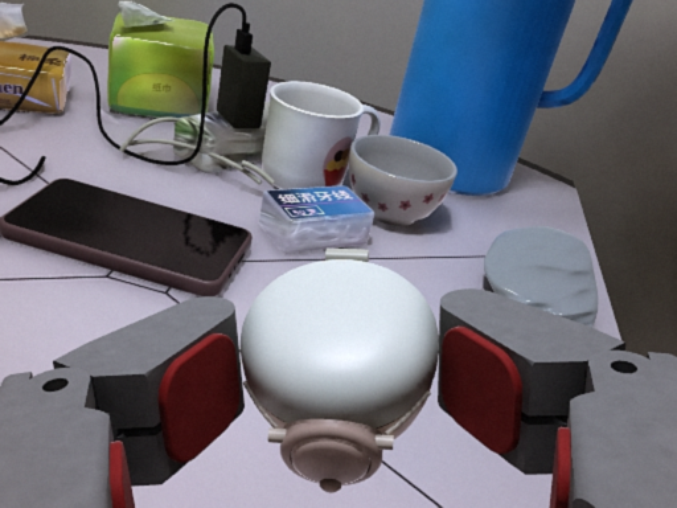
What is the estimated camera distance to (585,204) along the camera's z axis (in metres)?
1.165

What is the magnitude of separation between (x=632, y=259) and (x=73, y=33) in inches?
40.83

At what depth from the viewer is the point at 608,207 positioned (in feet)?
3.802

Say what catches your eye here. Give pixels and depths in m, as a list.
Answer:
- white printed bowl (418, 177): 0.674 m
- plastic box (315, 211): 0.560 m
- bottle cap (333, 417): 0.189 m
- black smartphone (69, 230): 0.496 m
- black charger (239, 101): 0.634 m
- tissue (132, 16): 0.704 m

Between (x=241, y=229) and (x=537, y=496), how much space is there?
0.951ft

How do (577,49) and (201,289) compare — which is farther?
(577,49)

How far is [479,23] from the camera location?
638 millimetres

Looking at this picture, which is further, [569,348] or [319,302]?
[319,302]

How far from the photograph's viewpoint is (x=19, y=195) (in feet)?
1.801

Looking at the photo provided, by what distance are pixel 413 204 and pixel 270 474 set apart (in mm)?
303

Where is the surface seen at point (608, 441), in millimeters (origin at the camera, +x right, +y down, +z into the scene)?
(54, 37, 139)

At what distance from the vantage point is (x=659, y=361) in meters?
0.166

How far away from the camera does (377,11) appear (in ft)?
3.556

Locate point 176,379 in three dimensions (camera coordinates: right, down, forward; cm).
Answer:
(-4.2, 3.2, 17.9)

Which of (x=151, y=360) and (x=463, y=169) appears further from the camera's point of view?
(x=463, y=169)

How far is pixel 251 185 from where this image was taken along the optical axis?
64.6 cm

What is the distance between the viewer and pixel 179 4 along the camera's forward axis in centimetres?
114.0

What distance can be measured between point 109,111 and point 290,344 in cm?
60.0
